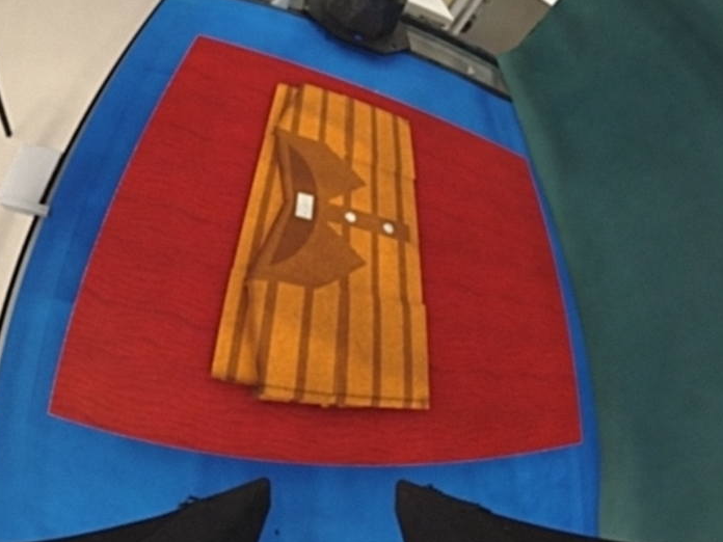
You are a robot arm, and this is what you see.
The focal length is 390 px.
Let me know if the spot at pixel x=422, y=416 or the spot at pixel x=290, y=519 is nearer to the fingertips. The spot at pixel x=422, y=416
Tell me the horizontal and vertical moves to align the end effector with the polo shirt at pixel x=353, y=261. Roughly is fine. 0.01 m right, 0.05 m up
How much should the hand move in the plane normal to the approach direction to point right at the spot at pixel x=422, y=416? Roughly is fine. 0.07 m right, 0.07 m down
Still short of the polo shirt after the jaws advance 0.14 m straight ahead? Yes
